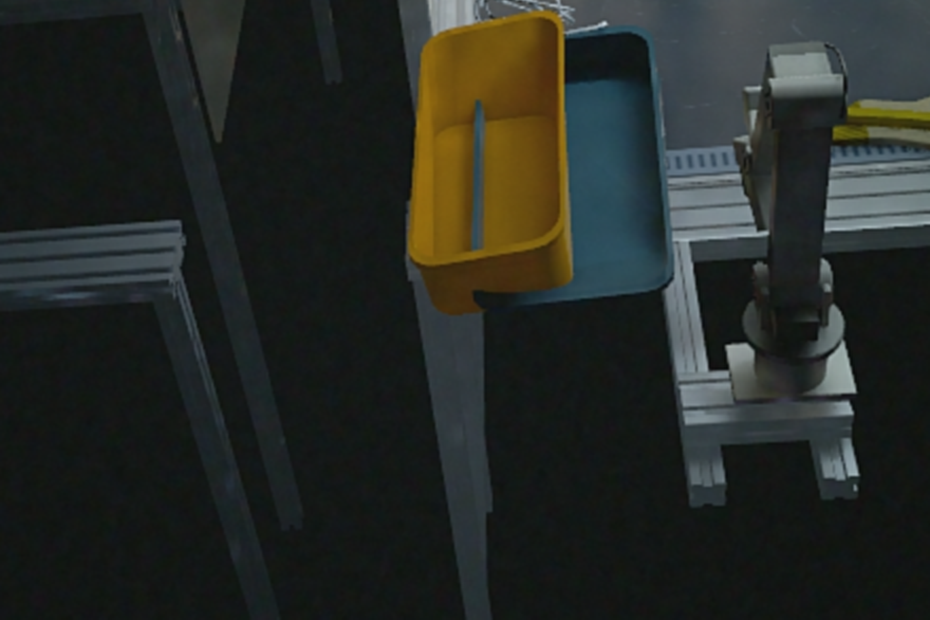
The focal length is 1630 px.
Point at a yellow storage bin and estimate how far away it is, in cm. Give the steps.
Pixel: (521, 132)
Edges: (414, 166), (566, 160)
Size in the image = √((566 − 414)² + (166 − 160)²) = 152 px
Physical size ≈ 15.3 cm
Distance from the camera = focal length × physical size ÷ size in the image = 1630 × 15.3 ÷ 152 = 164.1 cm
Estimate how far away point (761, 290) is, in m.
1.31
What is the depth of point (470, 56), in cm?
168.1
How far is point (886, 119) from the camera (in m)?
1.65
